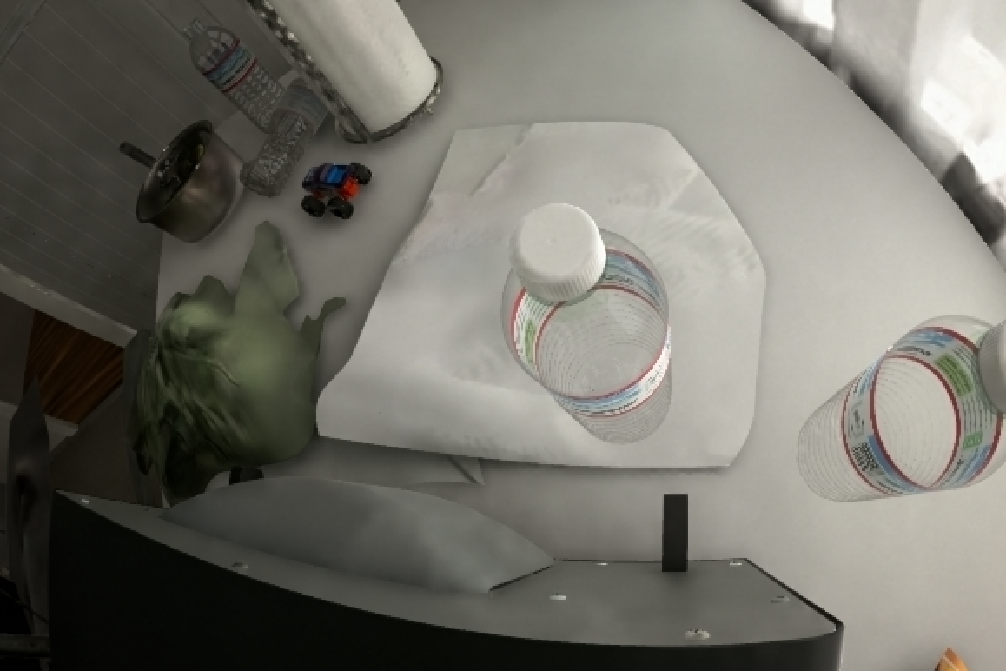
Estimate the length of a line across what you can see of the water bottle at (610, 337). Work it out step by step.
Real span ≈ 5.4 cm
Opposite edges: (529, 375), (668, 311)
Apparent span = √((668 − 529)² + (375 − 311)²) = 153 px
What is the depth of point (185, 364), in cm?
37.7
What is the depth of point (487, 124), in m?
0.437
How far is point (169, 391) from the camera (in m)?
0.399
